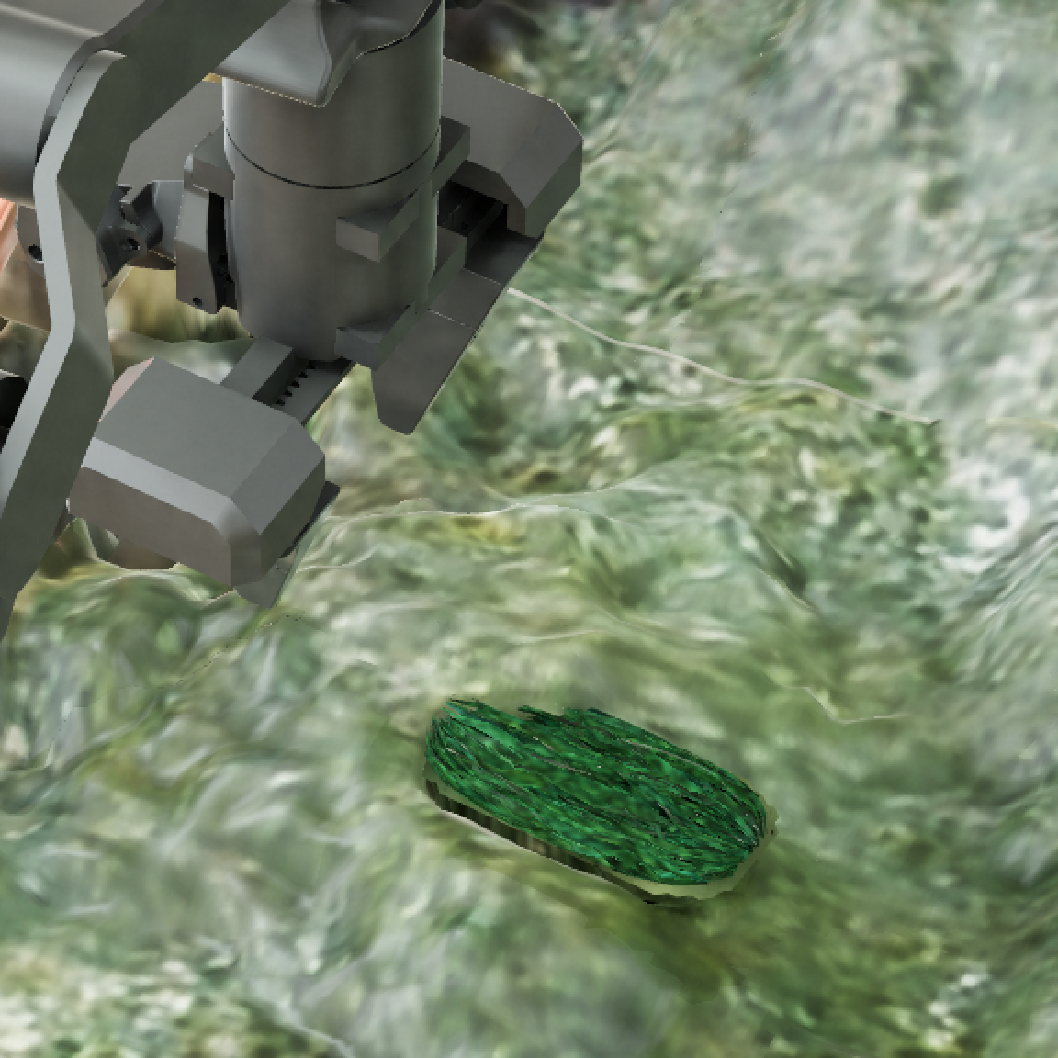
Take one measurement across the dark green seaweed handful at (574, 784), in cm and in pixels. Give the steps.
Physical size ≈ 11.1 cm
Edge pixels: (431, 722), (754, 862)
Size in the image = √((754 − 431)² + (862 − 722)²) = 352 px
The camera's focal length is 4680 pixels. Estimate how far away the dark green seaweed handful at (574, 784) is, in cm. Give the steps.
Depth = focal length × physical size / size in the image = 4680 × 11.1 / 352 = 147.6 cm
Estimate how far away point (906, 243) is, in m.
1.633
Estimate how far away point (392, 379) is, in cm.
135.3
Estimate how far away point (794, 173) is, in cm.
165.8
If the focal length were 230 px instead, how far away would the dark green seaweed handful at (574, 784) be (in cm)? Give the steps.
Depth = focal length × physical size / size in the image = 230 × 11.1 / 352 = 7.3 cm
